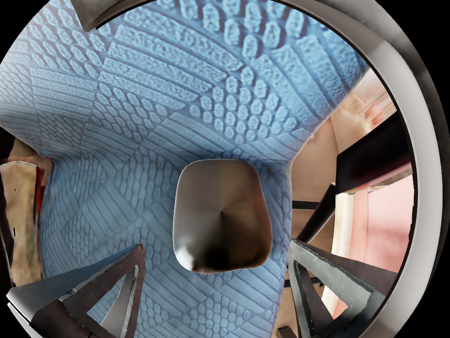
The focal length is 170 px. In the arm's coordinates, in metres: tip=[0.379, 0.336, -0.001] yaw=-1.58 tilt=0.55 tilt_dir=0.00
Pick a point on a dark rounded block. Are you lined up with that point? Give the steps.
Dark rounded block: at (206, 199)
Spot straight below the gripper: (215, 247)
Offset right in the picture ≈ -0.006 m
Offset up in the picture ≈ 0.035 m
Picture right, in the arm's axes = (cos(yaw), sin(yaw)) = (cos(-1.58), sin(-1.58)) = (-0.009, -1.000)
Picture up, in the arm's axes = (-sin(yaw), cos(yaw)) = (1.000, -0.009)
Move = offset right · picture right + offset up · picture up = -0.006 · (-0.009, -1.000) + 0.035 · (1.000, -0.009) = (0.035, 0.006) m
Target = tip + move = (0.379, 0.336) + (0.035, 0.006) = (0.414, 0.342) m
Distance to move = √(0.035² + 0.006²) = 0.036 m
Lined up (within 0.02 m)? 0.036 ≥ 0.02, so no
